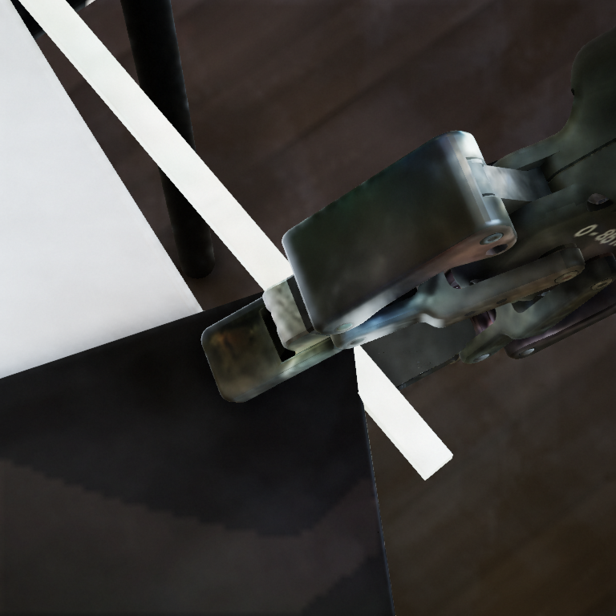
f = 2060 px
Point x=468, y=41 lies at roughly 1327 millimetres from the camera.
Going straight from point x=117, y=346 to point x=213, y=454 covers 42 millimetres.
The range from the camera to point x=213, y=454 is 576 millimetres.
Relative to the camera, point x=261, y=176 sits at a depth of 1303 millimetres.
